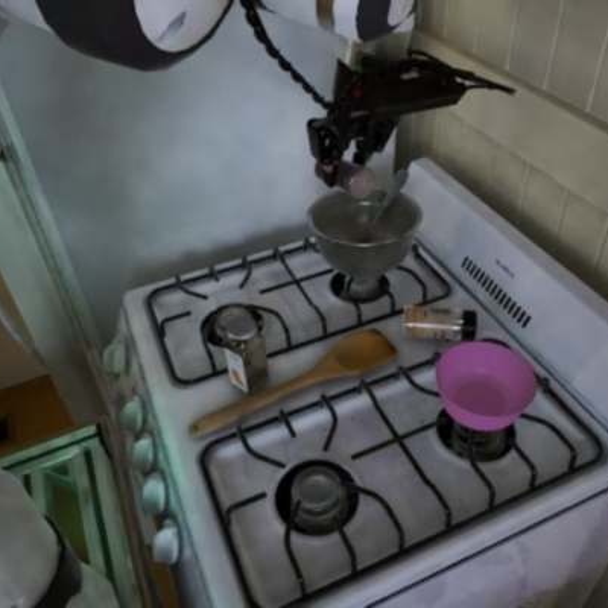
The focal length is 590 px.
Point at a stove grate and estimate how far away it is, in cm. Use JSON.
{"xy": [228, 511], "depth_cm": 65.3}
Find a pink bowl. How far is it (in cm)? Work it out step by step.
Pixel: (478, 368)
Edge pixels: (448, 348), (517, 417)
Span in the image = √((517 − 448)² + (417 − 348)²) = 98 px
Real span ≈ 12.0 cm
Distance from the camera = focal length × real span ÷ span in the image = 590 × 12.0 ÷ 98 = 72.2 cm
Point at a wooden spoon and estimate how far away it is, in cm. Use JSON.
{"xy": [376, 345], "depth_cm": 84.7}
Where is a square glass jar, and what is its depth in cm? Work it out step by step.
Pixel: (251, 359)
Edge pixels: (226, 360), (265, 352)
Span in the image = √((265 − 226)² + (360 − 352)²) = 40 px
Real span ≈ 5.2 cm
Distance from the camera = focal length × real span ÷ span in the image = 590 × 5.2 ÷ 40 = 76.7 cm
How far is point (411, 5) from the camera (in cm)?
61.8
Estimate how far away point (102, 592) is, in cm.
58.8
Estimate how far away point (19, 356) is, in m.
2.011
